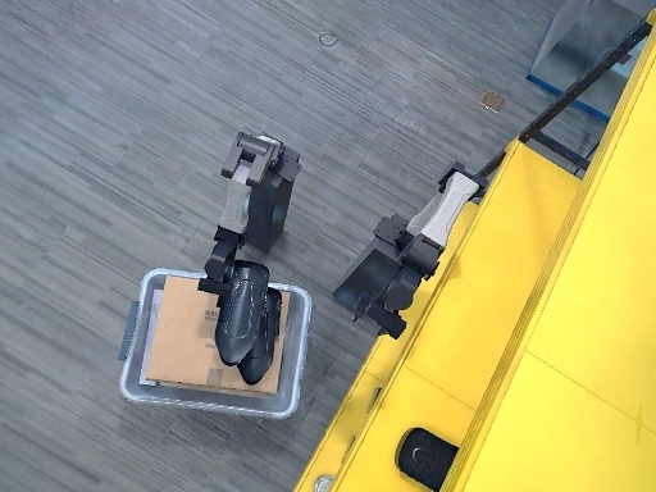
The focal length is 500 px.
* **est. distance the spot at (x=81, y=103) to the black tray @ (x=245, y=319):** 1.59 meters.
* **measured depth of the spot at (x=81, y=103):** 2.41 meters.
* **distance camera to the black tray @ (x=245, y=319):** 1.52 meters.
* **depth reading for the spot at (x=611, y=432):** 0.84 meters.
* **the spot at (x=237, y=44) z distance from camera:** 2.63 meters.
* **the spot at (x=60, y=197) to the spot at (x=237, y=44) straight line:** 1.19 meters.
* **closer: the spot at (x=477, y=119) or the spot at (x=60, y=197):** The spot at (x=60, y=197).
